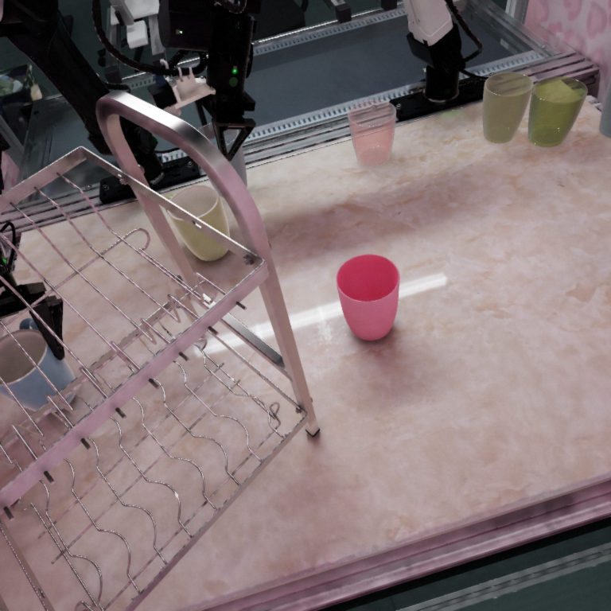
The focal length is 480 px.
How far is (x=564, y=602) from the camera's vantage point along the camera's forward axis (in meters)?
1.070

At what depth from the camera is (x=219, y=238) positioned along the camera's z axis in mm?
344

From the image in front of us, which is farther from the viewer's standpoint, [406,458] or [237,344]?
[237,344]

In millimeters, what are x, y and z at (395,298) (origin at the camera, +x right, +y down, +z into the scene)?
(112, -8, 597)

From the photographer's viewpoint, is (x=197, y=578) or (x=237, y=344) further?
(x=237, y=344)

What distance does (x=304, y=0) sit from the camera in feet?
6.917

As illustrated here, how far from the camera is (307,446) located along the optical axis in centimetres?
58.3

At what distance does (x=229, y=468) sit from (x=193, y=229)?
0.351 metres

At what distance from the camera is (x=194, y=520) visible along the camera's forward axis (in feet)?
1.804

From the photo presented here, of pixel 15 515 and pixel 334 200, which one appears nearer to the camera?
pixel 15 515

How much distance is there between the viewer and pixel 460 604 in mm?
968

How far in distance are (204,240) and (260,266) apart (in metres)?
0.458

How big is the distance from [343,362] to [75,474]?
36.8 cm

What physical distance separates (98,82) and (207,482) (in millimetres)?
630

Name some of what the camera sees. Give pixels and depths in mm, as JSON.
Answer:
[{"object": "clear green cup", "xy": [499, 114], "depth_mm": 821}, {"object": "clear pink cup", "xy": [376, 120], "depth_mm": 882}, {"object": "silver dish rack", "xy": [163, 118], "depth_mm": 294}]

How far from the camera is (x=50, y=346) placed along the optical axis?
0.600m

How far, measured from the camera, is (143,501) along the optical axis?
572mm

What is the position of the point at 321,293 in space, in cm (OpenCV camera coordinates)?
(2.4, -1.7, 72.3)
